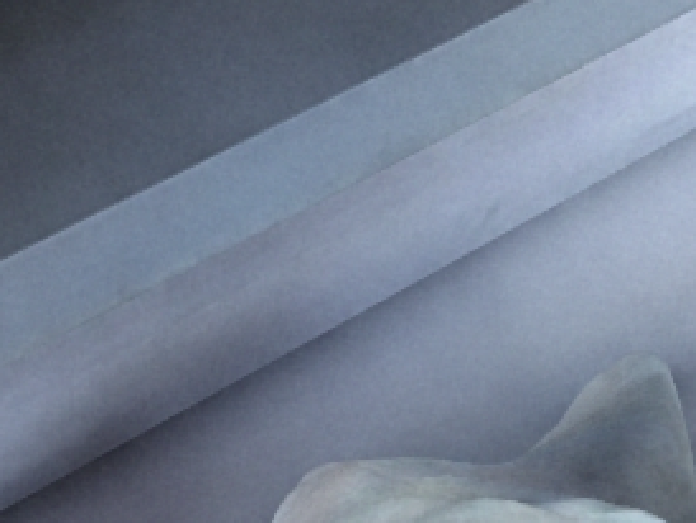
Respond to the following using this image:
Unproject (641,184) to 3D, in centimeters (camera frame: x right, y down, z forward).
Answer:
(5.9, -1.6, 45.2)

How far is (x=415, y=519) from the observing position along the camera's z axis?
11.96 inches

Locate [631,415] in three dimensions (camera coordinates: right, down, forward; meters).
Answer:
(0.045, 0.024, 0.350)

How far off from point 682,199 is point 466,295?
0.171 ft

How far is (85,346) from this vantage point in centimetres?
38.4

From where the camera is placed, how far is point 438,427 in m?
0.402

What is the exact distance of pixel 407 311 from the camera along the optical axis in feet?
1.398

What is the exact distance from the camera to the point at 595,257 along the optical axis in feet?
1.428

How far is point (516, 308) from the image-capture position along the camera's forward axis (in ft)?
1.395

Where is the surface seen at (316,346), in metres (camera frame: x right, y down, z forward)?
(-0.006, 0.016, 0.420)

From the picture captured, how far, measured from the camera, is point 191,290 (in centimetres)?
39.4

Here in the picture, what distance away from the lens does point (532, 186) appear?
44.0 cm

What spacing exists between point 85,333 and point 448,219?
0.266 ft

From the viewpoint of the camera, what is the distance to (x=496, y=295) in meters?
0.428
